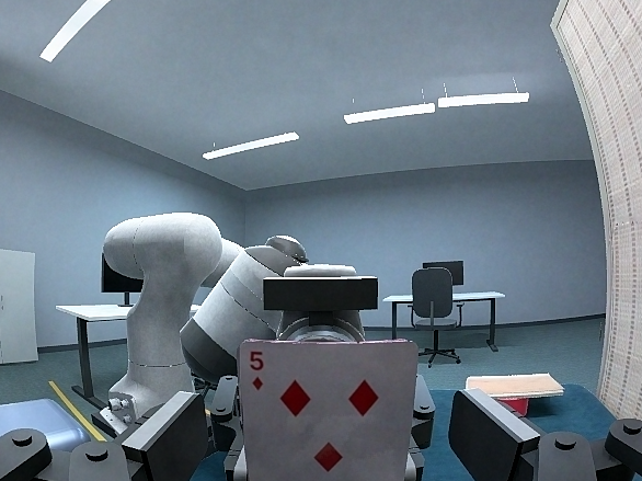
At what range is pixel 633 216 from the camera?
39.3 centimetres

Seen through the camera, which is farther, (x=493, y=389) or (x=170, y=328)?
(x=493, y=389)

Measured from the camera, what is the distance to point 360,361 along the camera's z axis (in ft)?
0.304

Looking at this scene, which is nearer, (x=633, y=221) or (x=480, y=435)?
(x=480, y=435)

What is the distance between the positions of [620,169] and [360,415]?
2.363ft

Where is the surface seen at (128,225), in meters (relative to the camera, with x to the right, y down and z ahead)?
(-0.326, -0.025, 0.461)

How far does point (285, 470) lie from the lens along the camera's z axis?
0.089 m

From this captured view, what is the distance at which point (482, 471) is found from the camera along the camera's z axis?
0.059 m

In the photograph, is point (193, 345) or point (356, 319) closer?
point (356, 319)

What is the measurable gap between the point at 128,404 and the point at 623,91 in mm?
1072

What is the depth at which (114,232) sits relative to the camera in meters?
0.462

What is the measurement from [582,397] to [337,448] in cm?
73.8

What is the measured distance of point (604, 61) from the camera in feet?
1.269

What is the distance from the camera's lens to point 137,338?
415 mm

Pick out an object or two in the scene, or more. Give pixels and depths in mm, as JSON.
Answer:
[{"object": "tan notebook", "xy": [490, 388], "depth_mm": 526}]

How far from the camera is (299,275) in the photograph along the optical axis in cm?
26.8

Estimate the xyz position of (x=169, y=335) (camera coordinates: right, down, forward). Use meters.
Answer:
(-0.237, 0.150, 0.434)

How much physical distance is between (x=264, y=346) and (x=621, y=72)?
2.455 ft
